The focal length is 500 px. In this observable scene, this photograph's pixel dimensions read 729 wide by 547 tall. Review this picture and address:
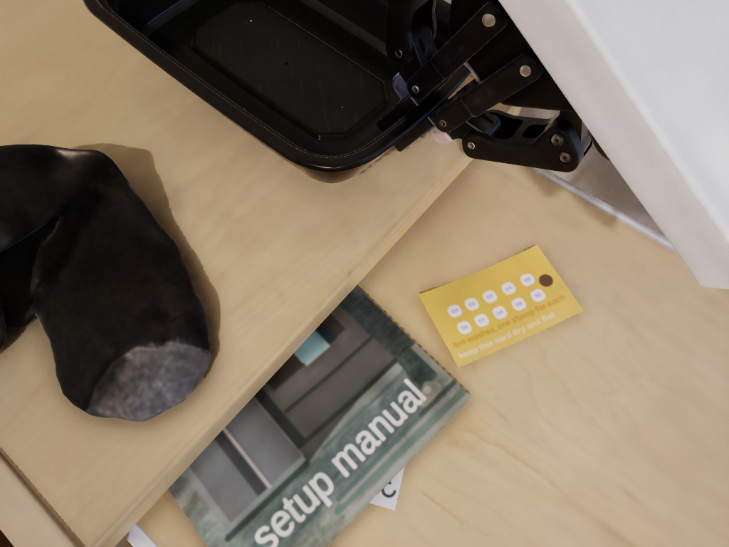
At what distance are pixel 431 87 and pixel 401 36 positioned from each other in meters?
0.027

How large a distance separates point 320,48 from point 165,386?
0.772 feet

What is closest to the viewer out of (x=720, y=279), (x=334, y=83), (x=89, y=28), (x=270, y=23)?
(x=720, y=279)

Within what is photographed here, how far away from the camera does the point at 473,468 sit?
27.1 centimetres

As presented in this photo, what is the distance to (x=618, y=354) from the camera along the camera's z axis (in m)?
0.302

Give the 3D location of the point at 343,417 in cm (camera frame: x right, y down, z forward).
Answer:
(-1.2, 8.1, 28.0)

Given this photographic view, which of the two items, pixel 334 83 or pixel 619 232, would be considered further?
pixel 619 232

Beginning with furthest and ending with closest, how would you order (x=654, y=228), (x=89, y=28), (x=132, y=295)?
(x=654, y=228) > (x=89, y=28) > (x=132, y=295)

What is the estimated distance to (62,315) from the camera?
0.253 m

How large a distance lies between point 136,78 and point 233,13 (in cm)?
8.3

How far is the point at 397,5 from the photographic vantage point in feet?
0.733

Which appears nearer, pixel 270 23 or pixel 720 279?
pixel 720 279

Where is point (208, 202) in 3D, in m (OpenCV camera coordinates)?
(-0.096, -0.044, 0.306)

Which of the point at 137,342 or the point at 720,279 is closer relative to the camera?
the point at 720,279

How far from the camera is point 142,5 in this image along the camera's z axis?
1.067 feet

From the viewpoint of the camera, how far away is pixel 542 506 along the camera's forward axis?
0.862ft

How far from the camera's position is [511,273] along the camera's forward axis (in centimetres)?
32.4

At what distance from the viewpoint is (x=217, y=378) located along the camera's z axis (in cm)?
25.6

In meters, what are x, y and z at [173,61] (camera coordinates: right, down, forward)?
(-0.105, -0.117, 0.274)

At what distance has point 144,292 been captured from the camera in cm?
25.5

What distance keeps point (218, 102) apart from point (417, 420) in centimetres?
20.2

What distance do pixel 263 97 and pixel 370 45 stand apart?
0.284 ft

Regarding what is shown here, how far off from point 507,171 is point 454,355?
0.152m
